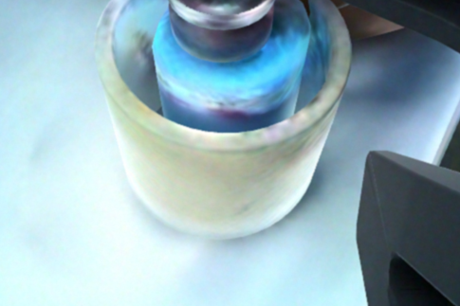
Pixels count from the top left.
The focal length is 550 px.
| finger-to-pixel (211, 55) gap | 10.6 cm. |
| approach-axis distance from the fingertips to pixel (209, 16) | 9.5 cm. |
